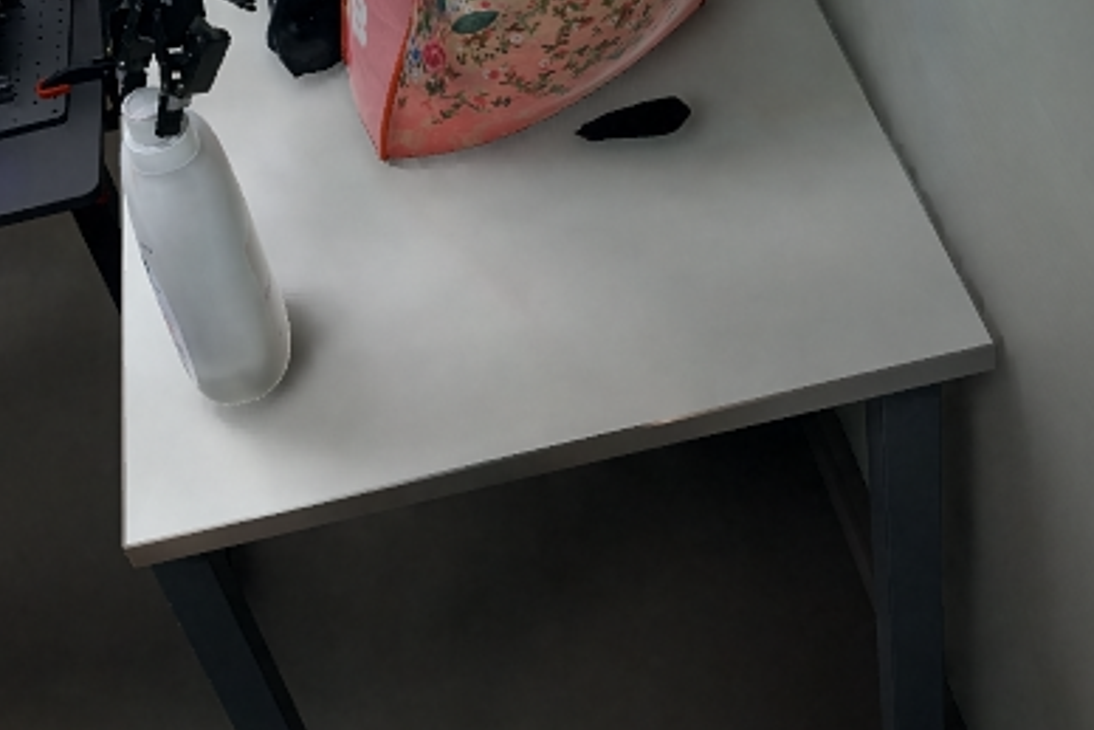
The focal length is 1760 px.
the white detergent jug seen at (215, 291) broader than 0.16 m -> No.
